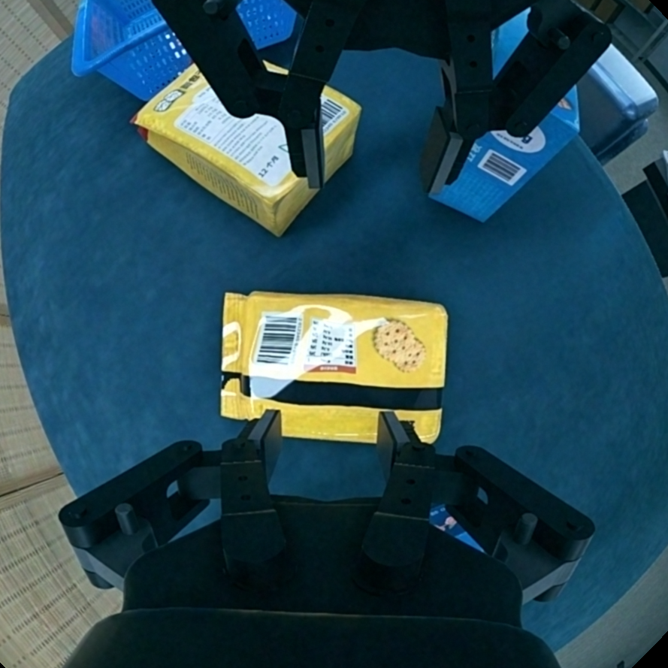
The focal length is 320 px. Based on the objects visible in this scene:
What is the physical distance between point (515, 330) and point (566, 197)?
0.163 m

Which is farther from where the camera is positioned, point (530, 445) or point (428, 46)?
point (530, 445)

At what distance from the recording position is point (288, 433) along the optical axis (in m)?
0.186

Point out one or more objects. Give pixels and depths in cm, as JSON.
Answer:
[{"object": "blue basket", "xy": [107, 34], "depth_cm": 20.8}]

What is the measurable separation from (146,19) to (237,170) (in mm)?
477

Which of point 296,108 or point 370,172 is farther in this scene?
point 370,172

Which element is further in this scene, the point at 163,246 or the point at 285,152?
the point at 163,246

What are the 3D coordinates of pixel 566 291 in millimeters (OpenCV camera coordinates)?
(218, -37, 242)

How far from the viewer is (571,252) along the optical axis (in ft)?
0.802

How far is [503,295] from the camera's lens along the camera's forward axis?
0.241 metres

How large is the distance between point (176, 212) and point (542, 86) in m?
0.277

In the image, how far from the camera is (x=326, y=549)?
59 millimetres

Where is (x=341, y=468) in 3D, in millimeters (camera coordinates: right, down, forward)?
(7, 104, 232)

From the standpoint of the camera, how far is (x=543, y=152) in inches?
5.43

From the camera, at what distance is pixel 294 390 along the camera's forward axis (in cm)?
18.5

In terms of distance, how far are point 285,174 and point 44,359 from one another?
30.6 cm

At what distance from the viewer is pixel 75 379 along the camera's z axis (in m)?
0.236

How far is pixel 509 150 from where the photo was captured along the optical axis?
0.152m
